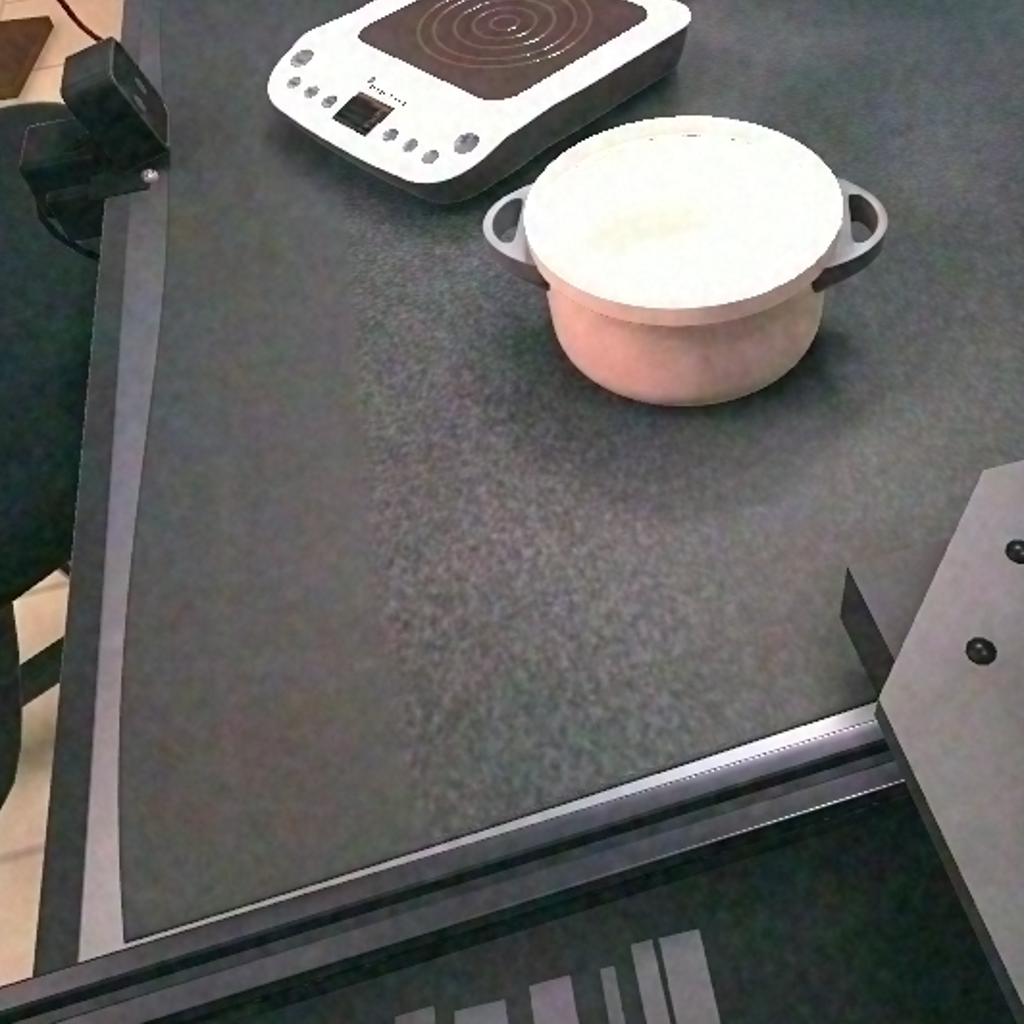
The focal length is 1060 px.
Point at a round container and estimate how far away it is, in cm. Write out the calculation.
Pixel: (740, 276)
Edges: (562, 348), (815, 154)
Size in the image = sqrt((815 - 562)^2 + (348 - 154)^2) = 319 px
True size: about 12.4 cm
Depth = focal length * true size / size in the image = 1060 * 12.4 / 319 = 41.2 cm
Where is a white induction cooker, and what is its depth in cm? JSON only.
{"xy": [476, 54], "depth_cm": 51.6}
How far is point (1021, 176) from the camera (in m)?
0.488
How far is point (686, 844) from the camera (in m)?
0.275
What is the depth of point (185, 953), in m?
0.263
